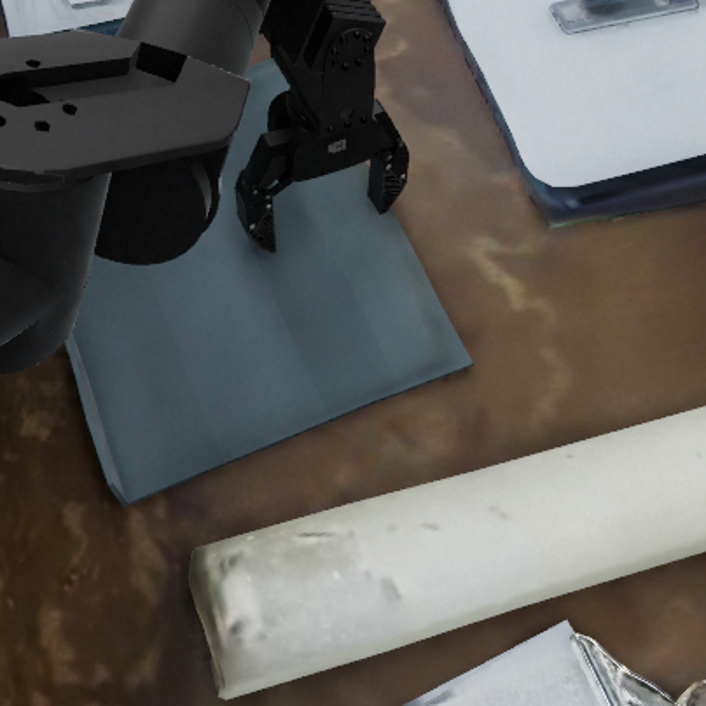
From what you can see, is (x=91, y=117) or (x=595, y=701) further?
(x=595, y=701)

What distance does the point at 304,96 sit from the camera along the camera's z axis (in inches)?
25.30

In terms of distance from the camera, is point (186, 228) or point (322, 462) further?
point (322, 462)

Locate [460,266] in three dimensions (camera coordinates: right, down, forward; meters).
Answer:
(0.095, -0.077, 0.789)

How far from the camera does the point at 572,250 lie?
0.800 metres

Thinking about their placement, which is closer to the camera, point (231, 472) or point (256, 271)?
point (231, 472)

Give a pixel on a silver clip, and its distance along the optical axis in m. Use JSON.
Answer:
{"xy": [626, 703], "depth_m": 0.594}

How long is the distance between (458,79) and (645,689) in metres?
0.595

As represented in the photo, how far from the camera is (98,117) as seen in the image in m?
0.324

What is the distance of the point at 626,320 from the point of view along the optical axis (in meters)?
0.763

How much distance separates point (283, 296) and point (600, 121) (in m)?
0.365

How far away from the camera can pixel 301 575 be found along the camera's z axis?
21.83 inches

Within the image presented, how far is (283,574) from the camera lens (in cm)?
55.5

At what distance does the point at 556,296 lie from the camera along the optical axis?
2.541 ft

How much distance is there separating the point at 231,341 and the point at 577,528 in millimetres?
318

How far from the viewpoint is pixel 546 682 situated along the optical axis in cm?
61.1

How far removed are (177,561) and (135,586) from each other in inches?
1.32

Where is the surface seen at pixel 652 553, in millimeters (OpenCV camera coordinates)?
(195, 130, 594)

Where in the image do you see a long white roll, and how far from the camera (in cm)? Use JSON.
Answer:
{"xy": [357, 602], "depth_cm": 55.3}
